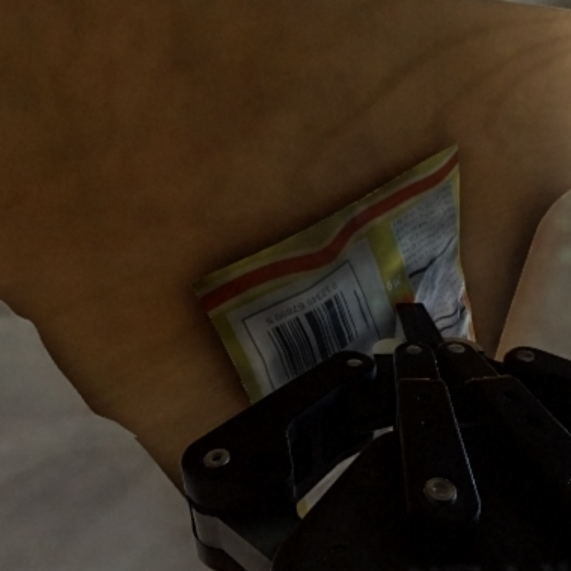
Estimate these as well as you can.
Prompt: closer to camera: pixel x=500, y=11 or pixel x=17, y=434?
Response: pixel x=17, y=434

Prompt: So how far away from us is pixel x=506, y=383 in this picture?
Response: 9.5 centimetres

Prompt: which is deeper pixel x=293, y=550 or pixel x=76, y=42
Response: pixel x=76, y=42

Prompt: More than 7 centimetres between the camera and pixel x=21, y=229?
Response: yes

